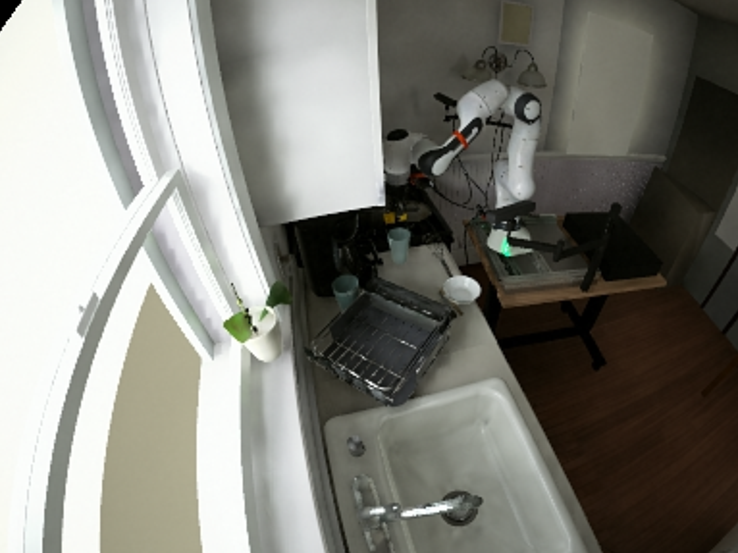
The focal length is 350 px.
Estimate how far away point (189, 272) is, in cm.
61.0
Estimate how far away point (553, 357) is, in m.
2.171
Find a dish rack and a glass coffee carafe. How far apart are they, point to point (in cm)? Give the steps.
Dish rack: at (395, 372), depth ≈ 100.2 cm
Glass coffee carafe: at (351, 266), depth ≈ 123.0 cm
Difference across the image ≈ 38.1 cm
Depth difference = 123.0 − 100.2 = 22.8 cm
Distance = √(difference across the image² + depth difference²) = √(38.1² + 22.8²) = 44.4 cm
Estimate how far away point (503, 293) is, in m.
1.434
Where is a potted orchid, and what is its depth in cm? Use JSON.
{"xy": [241, 328], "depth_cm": 59.6}
